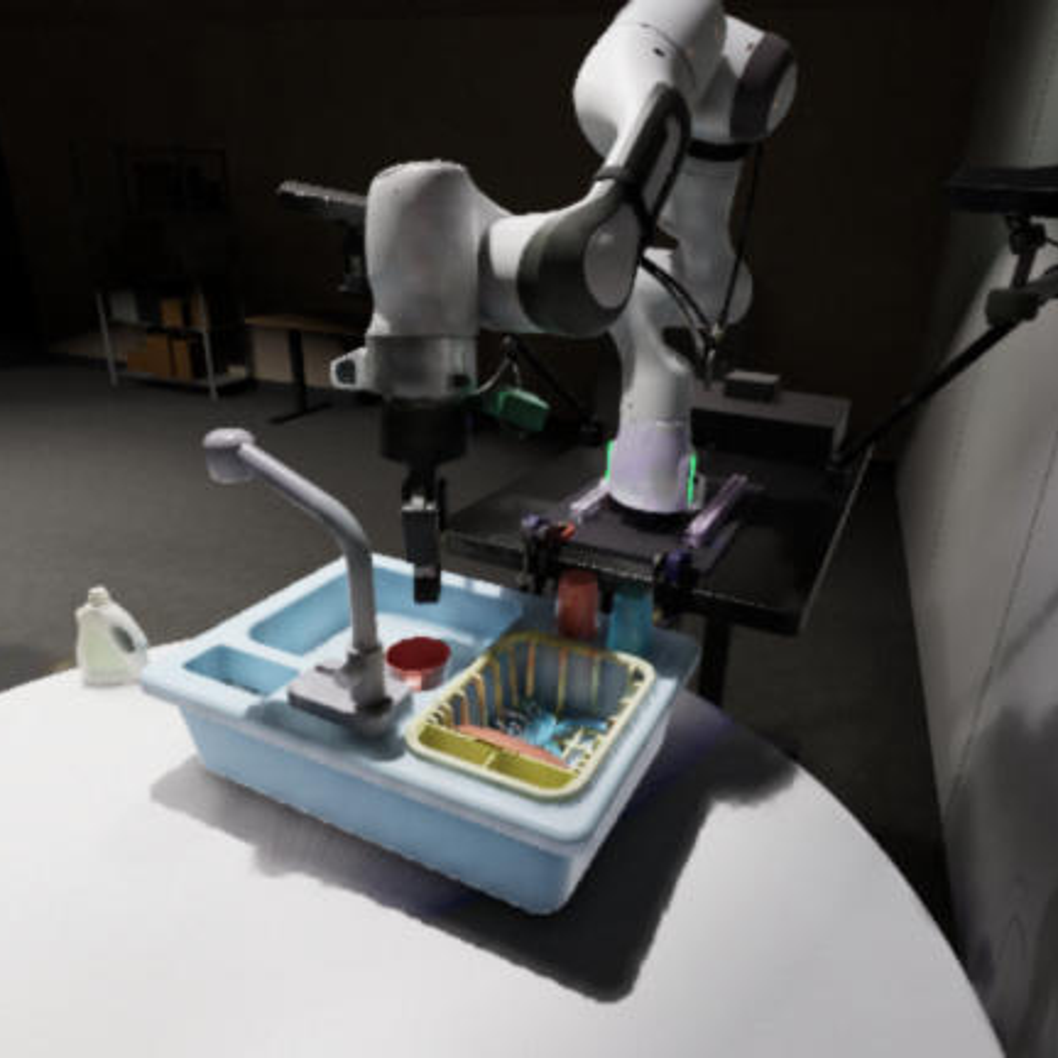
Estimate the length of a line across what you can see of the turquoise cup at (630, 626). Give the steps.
Real size ≈ 6.1 cm
Edge pixels: (630, 582), (630, 655)
Size in the image = 655 - 582 = 73 px
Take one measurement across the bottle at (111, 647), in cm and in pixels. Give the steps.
Real size ≈ 8.4 cm
Edge pixels: (108, 595), (114, 680)
Size in the image = √((114 - 108)² + (680 - 595)²) = 85 px
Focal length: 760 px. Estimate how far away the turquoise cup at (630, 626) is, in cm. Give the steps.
Depth = focal length · real size / size in the image = 760 · 6.1 / 73 = 63.5 cm
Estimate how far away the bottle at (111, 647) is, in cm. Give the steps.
Depth = focal length · real size / size in the image = 760 · 8.4 / 85 = 75.1 cm
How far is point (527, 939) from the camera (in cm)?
51.0
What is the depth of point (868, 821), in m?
2.090
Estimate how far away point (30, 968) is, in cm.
47.3
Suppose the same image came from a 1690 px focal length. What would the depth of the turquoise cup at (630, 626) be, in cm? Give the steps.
Depth = focal length · real size / size in the image = 1690 · 6.1 / 73 = 141.2 cm
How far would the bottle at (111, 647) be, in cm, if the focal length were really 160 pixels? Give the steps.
Depth = focal length · real size / size in the image = 160 · 8.4 / 85 = 15.8 cm
